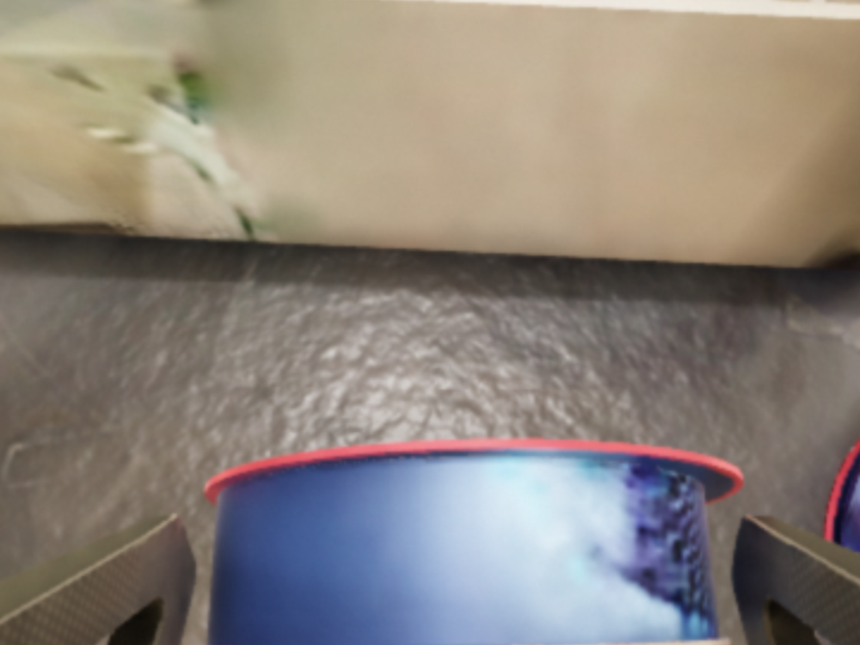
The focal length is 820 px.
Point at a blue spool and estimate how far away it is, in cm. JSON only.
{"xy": [402, 576], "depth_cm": 10.9}
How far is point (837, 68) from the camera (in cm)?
15.0
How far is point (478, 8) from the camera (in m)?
0.14
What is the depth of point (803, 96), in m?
0.16
